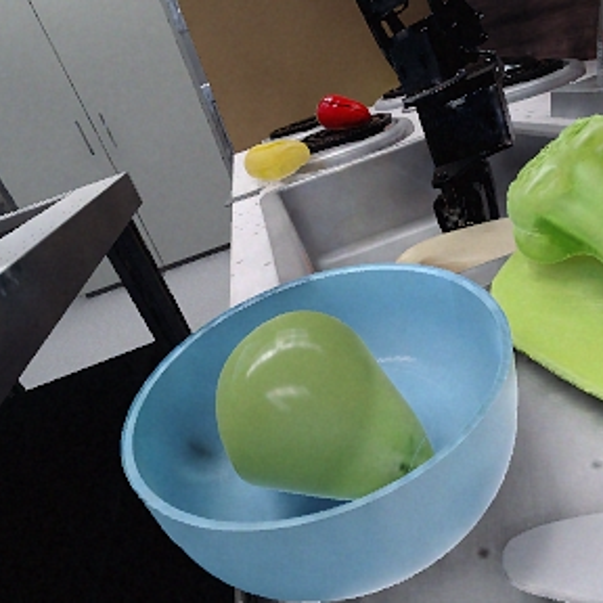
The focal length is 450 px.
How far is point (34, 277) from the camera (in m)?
0.259
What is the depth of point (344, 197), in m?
0.363
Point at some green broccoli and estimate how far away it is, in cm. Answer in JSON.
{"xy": [568, 181], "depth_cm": 10.3}
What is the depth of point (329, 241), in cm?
37.2
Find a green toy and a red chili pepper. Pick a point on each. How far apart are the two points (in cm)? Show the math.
Green toy: at (298, 428), depth ≈ 7.0 cm
Red chili pepper: at (356, 114), depth ≈ 38.7 cm
Offset across the image ≈ 18.6 cm
Depth offset = 38.7 - 7.0 = 31.7 cm
Distance = √(offset across the image² + depth offset²) = √(18.6² + 31.7²) = 36.8 cm
